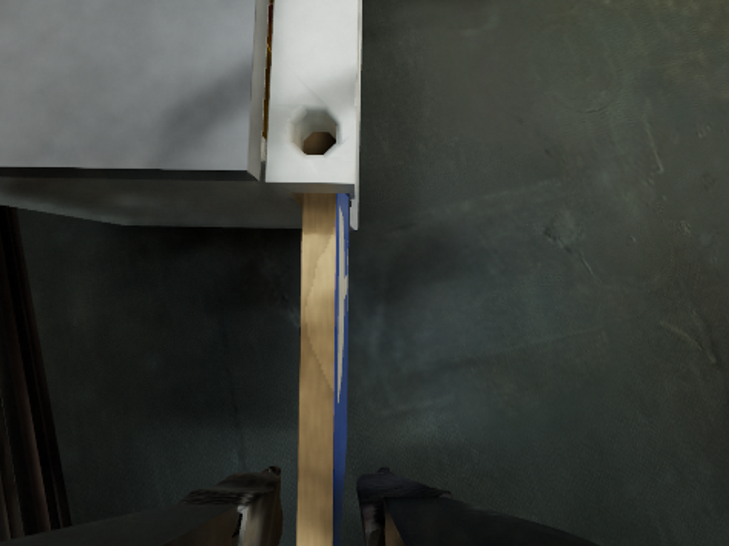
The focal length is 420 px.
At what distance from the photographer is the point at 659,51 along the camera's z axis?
8.48 inches

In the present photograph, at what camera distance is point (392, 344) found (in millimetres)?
218

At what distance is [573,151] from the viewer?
0.710ft

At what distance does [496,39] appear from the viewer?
0.702ft

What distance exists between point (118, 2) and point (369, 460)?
0.688 ft

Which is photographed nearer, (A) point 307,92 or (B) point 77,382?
(A) point 307,92

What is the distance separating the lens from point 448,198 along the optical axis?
0.22 m

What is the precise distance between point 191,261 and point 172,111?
166 mm

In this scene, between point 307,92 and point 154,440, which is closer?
point 307,92

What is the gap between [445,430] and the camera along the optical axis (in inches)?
8.66

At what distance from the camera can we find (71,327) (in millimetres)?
216

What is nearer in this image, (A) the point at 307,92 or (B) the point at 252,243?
(A) the point at 307,92

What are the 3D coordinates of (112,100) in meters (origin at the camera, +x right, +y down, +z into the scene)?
(-0.039, -0.027, 0.061)

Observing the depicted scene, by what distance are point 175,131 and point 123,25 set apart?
0.064ft

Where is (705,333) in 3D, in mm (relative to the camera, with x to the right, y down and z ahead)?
(169, 27, 220)

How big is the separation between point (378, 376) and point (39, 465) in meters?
0.16

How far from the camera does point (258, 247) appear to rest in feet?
0.71

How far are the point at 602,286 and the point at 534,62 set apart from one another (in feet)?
0.40

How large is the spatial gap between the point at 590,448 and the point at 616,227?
4.27 inches

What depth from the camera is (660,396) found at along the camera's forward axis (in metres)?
0.22

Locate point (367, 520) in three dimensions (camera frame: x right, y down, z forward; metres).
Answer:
(0.000, 0.042, 0.082)
